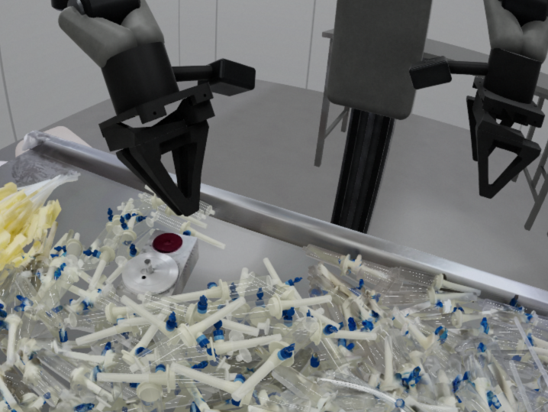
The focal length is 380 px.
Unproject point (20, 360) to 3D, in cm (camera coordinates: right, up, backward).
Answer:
(-21.6, -13.4, -25.8)

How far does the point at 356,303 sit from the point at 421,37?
486mm

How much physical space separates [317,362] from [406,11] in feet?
1.87

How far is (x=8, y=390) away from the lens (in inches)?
8.58

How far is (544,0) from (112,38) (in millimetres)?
401

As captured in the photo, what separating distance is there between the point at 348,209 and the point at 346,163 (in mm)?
137

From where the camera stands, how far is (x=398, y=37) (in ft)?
1.96

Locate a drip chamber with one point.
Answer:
(106,250)

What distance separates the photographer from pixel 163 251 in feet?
1.20

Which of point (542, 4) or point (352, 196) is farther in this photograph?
point (352, 196)

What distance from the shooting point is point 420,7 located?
0.55 m

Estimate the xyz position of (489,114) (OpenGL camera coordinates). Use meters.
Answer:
(0.206, 0.086, -0.316)

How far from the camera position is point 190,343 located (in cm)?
24.3

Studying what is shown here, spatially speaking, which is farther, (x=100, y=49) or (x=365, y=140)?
(x=365, y=140)

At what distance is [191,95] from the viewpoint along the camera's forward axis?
0.883ft

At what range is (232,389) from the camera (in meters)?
0.22

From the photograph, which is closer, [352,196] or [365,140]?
[365,140]

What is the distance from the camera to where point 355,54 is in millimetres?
644
